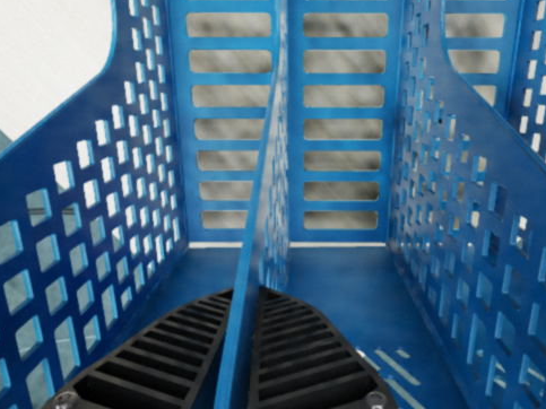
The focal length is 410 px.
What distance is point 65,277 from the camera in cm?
16.9

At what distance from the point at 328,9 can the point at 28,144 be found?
21.6cm

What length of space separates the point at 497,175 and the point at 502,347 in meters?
0.06

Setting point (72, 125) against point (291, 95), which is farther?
point (291, 95)

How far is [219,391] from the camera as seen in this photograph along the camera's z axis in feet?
0.21

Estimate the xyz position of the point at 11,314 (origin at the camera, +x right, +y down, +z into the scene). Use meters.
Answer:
(-0.084, 0.036, 0.140)

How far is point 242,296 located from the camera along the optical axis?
8.0 centimetres

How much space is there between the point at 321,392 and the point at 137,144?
20.4 centimetres

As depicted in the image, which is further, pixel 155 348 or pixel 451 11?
pixel 451 11

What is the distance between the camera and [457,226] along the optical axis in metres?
0.35

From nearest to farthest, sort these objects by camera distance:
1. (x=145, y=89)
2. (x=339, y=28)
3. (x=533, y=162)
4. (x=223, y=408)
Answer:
(x=223, y=408)
(x=533, y=162)
(x=145, y=89)
(x=339, y=28)

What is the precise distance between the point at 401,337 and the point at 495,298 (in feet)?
0.27

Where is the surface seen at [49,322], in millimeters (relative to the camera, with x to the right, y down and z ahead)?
(-83, 44, 159)

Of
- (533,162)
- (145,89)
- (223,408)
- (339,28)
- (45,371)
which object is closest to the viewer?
(223,408)

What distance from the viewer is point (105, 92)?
0.20 meters

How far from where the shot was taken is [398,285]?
26.7 centimetres

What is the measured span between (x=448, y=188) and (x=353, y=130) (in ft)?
0.50

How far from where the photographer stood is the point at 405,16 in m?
0.27

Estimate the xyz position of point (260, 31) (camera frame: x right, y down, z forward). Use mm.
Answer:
(-9, -133, 317)

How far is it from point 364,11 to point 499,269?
214 mm

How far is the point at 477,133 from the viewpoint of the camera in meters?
0.16

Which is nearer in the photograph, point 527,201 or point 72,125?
point 527,201

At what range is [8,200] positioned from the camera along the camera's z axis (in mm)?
138
